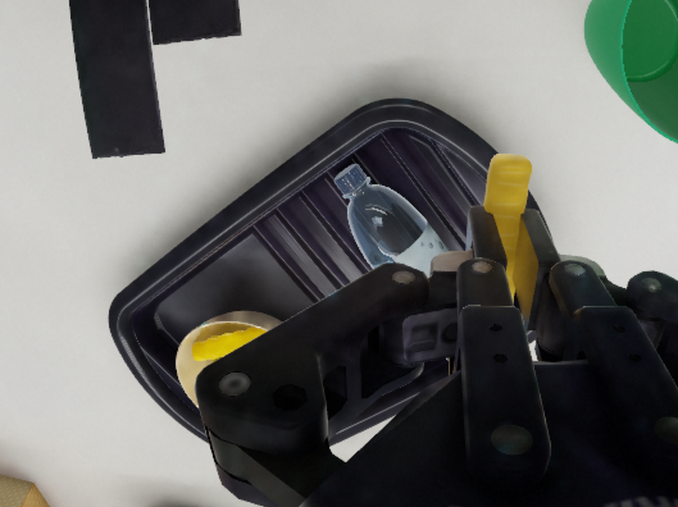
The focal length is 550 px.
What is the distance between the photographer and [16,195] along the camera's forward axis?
31.5 centimetres

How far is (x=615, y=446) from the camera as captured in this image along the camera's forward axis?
76mm

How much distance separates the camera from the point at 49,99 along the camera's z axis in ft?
0.927

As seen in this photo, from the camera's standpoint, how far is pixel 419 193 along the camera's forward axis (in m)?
0.276

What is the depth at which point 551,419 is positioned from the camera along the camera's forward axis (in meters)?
0.083

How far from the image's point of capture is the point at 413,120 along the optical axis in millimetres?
233

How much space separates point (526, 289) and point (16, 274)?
344mm

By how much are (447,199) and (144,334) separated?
20.1cm

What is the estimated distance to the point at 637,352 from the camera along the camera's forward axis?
86 mm

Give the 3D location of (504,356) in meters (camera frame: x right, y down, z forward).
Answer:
(0.028, 0.018, 0.089)

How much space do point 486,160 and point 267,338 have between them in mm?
166

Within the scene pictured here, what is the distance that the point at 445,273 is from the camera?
13.4 cm

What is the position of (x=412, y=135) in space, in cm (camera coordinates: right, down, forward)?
(3.6, -5.8, 26.3)

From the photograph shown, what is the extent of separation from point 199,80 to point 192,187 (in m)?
0.060

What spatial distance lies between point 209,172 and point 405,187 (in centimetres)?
10.5

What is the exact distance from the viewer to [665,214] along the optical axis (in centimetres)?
26.6

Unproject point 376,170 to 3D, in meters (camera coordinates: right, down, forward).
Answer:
(0.018, -0.041, 0.272)

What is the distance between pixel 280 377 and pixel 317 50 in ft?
0.654
